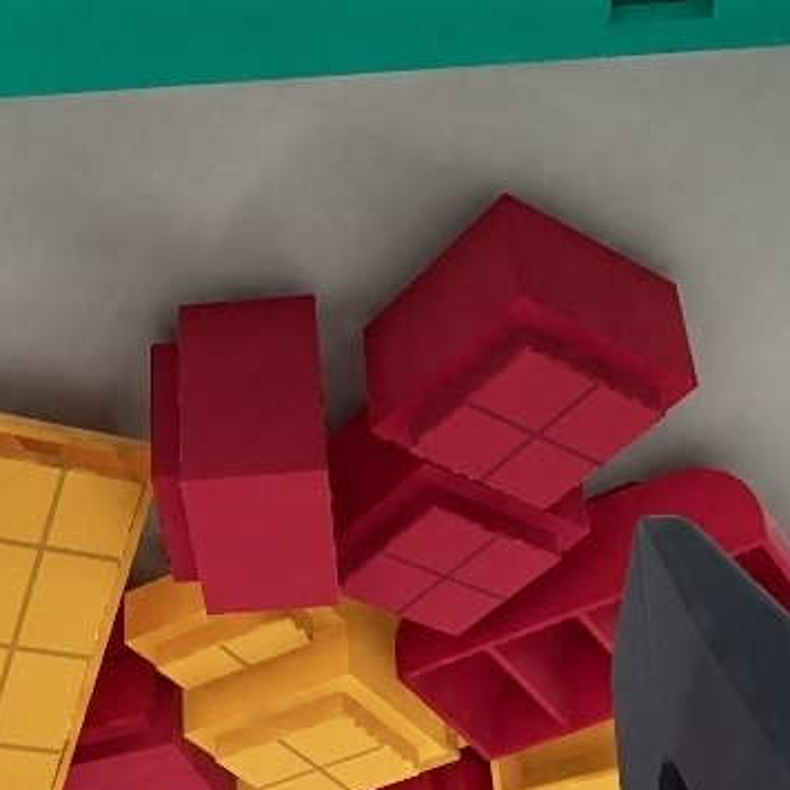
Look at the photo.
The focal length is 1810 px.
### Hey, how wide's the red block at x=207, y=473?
2.4 centimetres.

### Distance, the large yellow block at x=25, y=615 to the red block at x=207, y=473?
4.3 centimetres.

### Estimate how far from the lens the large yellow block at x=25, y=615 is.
26.2 centimetres.

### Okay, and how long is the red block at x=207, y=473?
4.4 centimetres.

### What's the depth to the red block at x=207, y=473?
23.5 centimetres.

